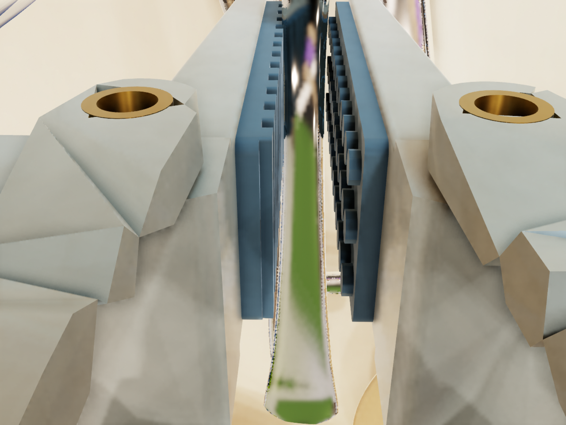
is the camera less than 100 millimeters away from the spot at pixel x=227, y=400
Yes.
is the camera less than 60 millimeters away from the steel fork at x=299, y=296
No.
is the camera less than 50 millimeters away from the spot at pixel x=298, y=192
No.
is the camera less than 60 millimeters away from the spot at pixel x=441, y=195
Yes.
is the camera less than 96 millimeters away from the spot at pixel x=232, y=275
Yes.
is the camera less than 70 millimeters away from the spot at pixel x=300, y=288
No.
